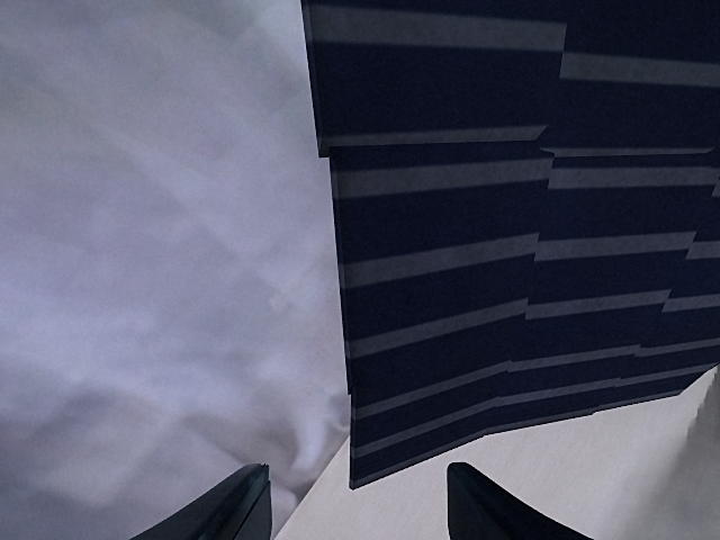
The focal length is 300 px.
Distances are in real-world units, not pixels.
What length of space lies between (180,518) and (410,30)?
0.12 meters

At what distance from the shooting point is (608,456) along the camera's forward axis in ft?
0.78

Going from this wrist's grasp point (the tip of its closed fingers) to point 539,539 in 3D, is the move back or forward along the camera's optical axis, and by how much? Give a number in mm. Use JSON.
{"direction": "back", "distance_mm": 40}

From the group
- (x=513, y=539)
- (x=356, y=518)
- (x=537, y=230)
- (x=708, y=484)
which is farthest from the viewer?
(x=356, y=518)

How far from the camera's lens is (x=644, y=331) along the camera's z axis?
13.9cm

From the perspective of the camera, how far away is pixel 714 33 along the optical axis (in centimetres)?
9.6

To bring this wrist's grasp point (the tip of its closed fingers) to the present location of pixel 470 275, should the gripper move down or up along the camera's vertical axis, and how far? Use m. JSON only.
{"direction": "up", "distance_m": 0.070}

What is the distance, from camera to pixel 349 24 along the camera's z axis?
67mm

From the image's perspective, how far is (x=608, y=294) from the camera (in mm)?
125

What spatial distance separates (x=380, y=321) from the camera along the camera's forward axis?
9.6cm

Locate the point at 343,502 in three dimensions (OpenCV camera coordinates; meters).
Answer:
(-0.021, 0.296, 0.376)

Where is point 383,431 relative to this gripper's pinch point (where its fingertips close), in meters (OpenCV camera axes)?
(0.010, -0.006, 0.026)

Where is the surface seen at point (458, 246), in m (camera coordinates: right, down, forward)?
(0.032, -0.008, 0.097)

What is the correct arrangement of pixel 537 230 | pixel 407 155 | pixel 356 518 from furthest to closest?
pixel 356 518, pixel 537 230, pixel 407 155

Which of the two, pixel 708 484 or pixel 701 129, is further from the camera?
pixel 708 484

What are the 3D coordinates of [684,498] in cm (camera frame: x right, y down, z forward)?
(21.9, 15.4, 19.9)

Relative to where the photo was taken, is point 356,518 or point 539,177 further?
point 356,518

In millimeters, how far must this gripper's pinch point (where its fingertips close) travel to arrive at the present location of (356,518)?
340

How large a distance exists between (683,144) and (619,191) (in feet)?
0.09

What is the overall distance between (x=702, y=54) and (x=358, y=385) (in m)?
0.16

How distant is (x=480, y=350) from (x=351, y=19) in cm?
11.4

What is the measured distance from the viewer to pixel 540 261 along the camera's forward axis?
112 millimetres

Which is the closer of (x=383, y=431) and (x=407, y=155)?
(x=407, y=155)

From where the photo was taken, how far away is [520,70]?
8.5 centimetres

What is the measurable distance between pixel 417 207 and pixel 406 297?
0.095 feet

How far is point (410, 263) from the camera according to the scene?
0.09 metres

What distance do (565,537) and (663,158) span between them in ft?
0.42
